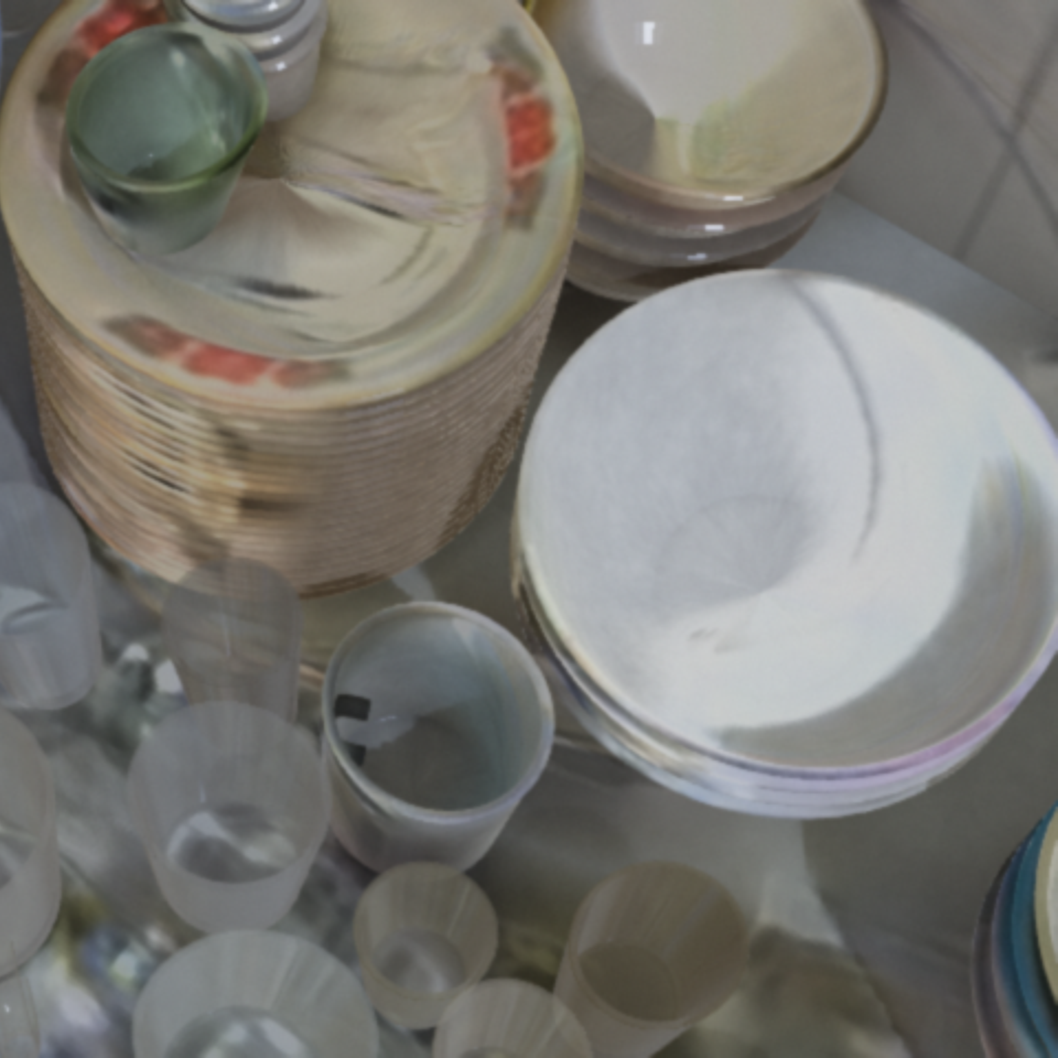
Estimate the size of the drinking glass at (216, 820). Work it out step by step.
True size: about 6.7 cm
Edge pixels: (145, 851), (325, 775)
Size in the image = sqrt((325 - 145)^2 + (851 - 775)^2) = 195 px
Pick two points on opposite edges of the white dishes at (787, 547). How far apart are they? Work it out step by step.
True size: about 19.4 cm
Edge pixels: (787, 268), (787, 778)
Size in the image = 778 - 268 = 510 px
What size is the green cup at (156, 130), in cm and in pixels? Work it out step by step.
True size: about 7.7 cm
Edge pixels: (109, 235), (204, 24)
Size in the image = sqrt((204 - 109)^2 + (235 - 24)^2) = 231 px
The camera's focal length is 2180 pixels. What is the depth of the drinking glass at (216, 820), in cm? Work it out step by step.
Depth = focal length * true size / size in the image = 2180 * 6.7 / 195 = 74.9 cm
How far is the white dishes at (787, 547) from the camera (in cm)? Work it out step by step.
Depth = focal length * true size / size in the image = 2180 * 19.4 / 510 = 82.9 cm
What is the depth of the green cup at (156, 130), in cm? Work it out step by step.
Depth = focal length * true size / size in the image = 2180 * 7.7 / 231 = 72.7 cm
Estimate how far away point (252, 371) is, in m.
0.707
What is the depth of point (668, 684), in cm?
80.1
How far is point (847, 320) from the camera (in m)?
0.821
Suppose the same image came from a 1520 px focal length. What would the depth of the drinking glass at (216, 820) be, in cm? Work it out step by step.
Depth = focal length * true size / size in the image = 1520 * 6.7 / 195 = 52.2 cm
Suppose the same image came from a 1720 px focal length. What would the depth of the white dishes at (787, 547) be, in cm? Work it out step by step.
Depth = focal length * true size / size in the image = 1720 * 19.4 / 510 = 65.4 cm
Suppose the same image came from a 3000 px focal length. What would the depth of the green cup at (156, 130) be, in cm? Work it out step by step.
Depth = focal length * true size / size in the image = 3000 * 7.7 / 231 = 100.0 cm
